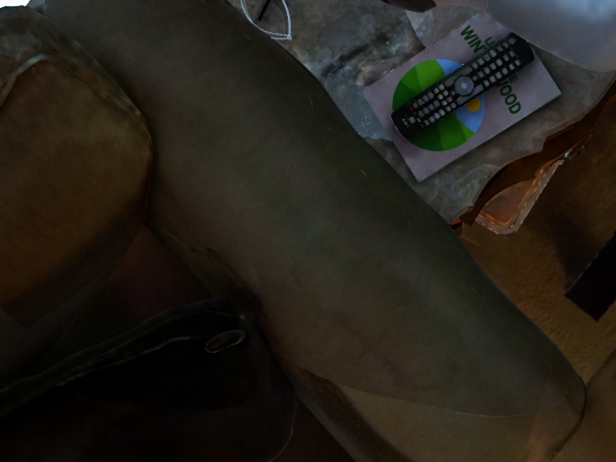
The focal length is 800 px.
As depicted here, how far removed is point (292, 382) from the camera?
1127 mm

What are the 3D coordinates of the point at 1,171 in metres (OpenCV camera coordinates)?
(-0.354, -0.069, 0.923)

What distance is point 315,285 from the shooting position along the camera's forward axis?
993mm

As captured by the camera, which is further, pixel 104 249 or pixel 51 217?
pixel 104 249

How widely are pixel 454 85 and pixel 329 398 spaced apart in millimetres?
449

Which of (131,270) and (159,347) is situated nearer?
(159,347)

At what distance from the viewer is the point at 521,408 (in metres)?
0.963

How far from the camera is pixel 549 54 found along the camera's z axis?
110.6 cm

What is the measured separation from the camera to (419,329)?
975 mm

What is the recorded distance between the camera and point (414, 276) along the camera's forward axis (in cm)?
98.2

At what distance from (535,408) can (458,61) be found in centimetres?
47.1

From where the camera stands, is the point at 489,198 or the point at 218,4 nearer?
the point at 218,4

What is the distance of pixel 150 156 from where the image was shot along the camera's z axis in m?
1.031

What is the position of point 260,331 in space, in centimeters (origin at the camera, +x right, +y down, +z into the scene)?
(-6.2, 13.2, 105.9)

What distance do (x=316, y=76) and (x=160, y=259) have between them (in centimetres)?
40.1

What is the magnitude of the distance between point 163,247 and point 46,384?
354 millimetres

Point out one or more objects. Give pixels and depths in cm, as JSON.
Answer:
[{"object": "black remote control", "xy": [424, 105], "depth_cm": 108.8}, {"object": "black pillow", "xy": [87, 432], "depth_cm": 97.9}]

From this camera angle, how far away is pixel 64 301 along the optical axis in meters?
1.116
